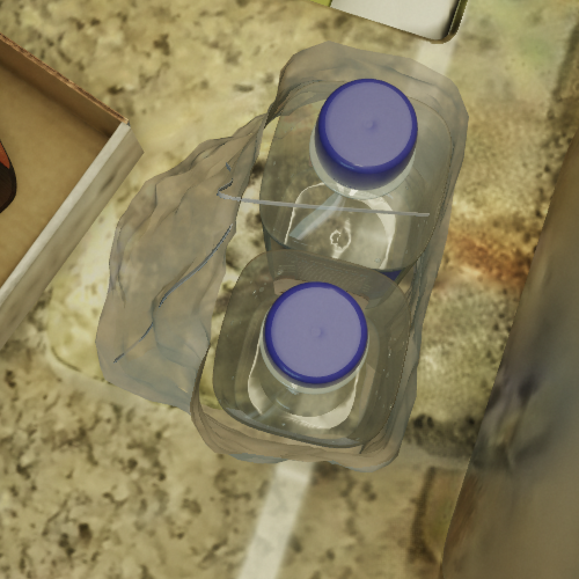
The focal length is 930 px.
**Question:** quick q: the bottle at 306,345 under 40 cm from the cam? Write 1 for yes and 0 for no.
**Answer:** 1

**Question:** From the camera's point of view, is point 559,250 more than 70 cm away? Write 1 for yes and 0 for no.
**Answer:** 0

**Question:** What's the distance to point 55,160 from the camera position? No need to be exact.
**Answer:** approx. 45 cm

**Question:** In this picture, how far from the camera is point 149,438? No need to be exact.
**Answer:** approx. 43 cm

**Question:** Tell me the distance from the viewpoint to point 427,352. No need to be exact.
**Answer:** approx. 44 cm

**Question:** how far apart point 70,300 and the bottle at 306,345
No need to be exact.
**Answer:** approx. 21 cm

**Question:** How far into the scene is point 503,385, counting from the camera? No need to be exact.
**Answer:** approx. 42 cm

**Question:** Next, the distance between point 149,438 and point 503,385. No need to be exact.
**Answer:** approx. 16 cm

